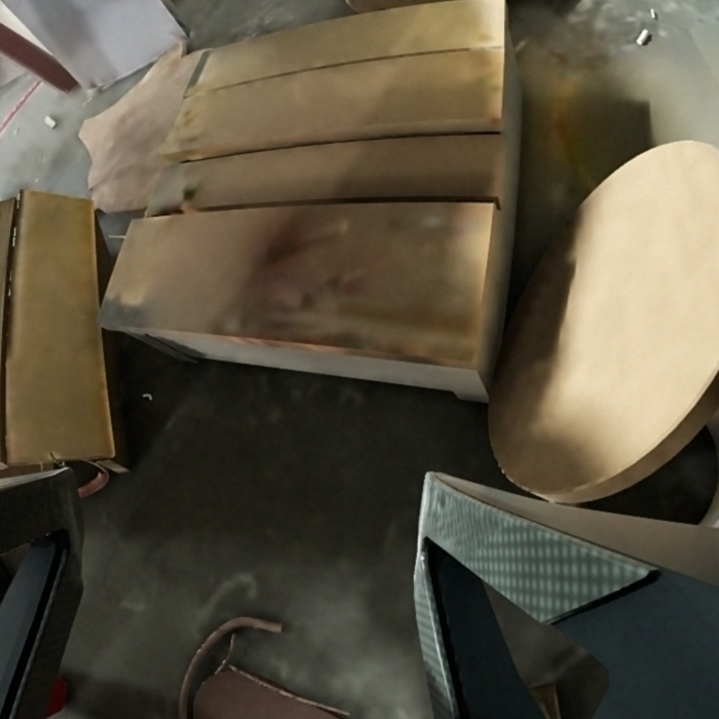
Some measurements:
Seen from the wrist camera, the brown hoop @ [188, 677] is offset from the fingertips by 2 inches to the left.
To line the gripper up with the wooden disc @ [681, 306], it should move 5 inches to the right and 1 inch up.
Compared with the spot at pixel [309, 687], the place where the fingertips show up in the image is higher.
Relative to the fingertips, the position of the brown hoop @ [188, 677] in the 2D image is lower.
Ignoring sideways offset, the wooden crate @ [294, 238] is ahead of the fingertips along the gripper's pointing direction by 7 inches.
